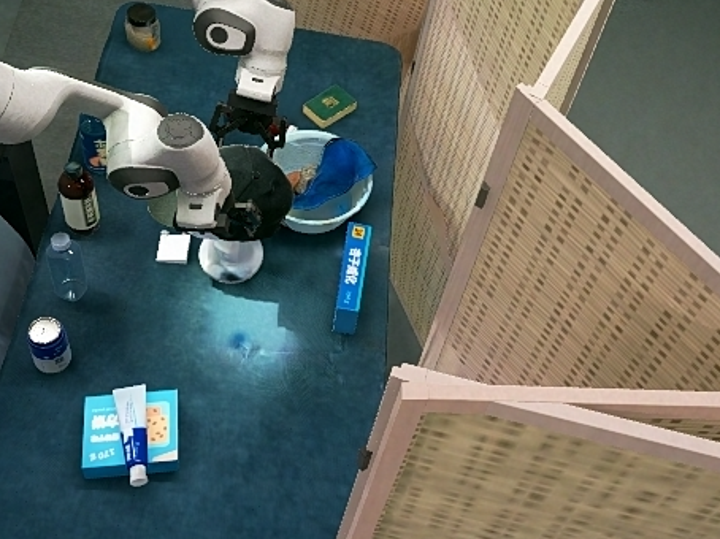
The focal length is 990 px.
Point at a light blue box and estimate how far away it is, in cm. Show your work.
Pixel: (100, 463)
Edges: (99, 396), (106, 476)
Span in the image = √((106 − 99)² + (476 − 396)²) = 80 px
Physical span ≈ 14.6 cm
Depth = focal length × physical span ÷ span in the image = 990 × 14.6 ÷ 80 = 180.7 cm
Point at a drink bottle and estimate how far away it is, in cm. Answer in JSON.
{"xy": [73, 208], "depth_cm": 196.5}
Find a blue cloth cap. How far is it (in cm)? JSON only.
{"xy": [332, 179], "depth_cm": 218.9}
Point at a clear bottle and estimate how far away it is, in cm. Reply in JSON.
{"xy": [72, 287], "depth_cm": 192.5}
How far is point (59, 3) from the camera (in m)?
3.412
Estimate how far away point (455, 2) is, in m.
2.124
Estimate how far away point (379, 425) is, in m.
1.057
